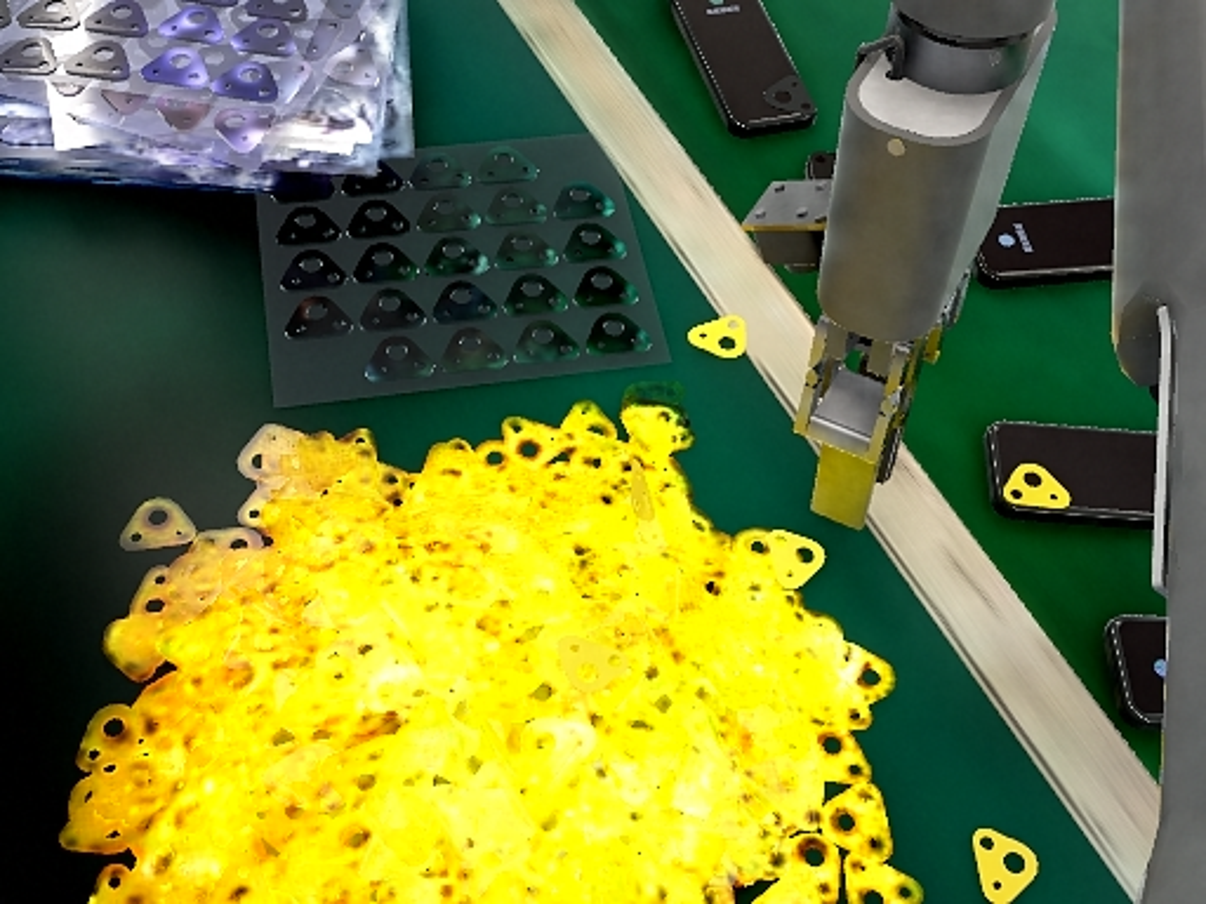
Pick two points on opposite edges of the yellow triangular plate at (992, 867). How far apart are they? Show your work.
Real size ≈ 2.2 cm
Edge pixels: (1000, 833), (1013, 896)
Size in pixels = sqrt((1013 - 1000)^2 + (896 - 833)^2) = 64 px
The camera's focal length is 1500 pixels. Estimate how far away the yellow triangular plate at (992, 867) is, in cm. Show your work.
Depth = focal length * real size / size in pixels = 1500 * 2.2 / 64 = 51.6 cm
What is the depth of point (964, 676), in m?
0.583
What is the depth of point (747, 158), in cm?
74.4
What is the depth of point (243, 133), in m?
0.638
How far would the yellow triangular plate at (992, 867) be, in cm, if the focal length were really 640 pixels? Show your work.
Depth = focal length * real size / size in pixels = 640 * 2.2 / 64 = 22.0 cm
